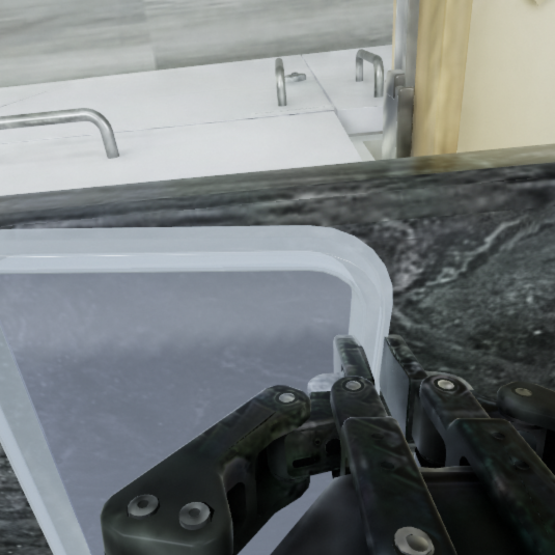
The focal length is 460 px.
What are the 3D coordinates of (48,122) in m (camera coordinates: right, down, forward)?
(-0.139, -0.093, 0.275)

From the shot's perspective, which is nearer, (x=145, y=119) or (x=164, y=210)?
(x=164, y=210)

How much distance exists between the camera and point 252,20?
0.90 metres

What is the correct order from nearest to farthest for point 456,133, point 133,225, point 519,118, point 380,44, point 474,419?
point 474,419
point 133,225
point 456,133
point 519,118
point 380,44

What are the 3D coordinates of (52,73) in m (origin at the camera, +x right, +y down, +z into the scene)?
(-0.466, -0.423, 0.944)

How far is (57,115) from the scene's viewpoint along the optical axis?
27.3cm

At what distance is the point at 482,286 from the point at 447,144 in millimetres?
84

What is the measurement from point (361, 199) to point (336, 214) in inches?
0.41

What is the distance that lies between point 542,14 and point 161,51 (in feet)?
2.69

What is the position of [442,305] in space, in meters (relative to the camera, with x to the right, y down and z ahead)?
(0.067, 0.012, 0.188)

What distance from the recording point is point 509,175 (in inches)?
6.62

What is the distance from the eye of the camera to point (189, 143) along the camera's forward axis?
30.1cm

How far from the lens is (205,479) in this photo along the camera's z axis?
88 millimetres

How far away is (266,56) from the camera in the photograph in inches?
36.70

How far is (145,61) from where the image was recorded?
935 millimetres

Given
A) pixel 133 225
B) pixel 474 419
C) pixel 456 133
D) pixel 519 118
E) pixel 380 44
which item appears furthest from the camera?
pixel 380 44

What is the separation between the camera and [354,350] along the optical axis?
0.15m

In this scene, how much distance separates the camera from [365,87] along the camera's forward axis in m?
0.43

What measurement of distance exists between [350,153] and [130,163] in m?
0.13

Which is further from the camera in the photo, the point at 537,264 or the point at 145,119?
the point at 145,119

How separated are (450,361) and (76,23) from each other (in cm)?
99.9

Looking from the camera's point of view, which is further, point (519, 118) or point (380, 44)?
point (380, 44)

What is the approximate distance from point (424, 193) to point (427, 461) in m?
0.09
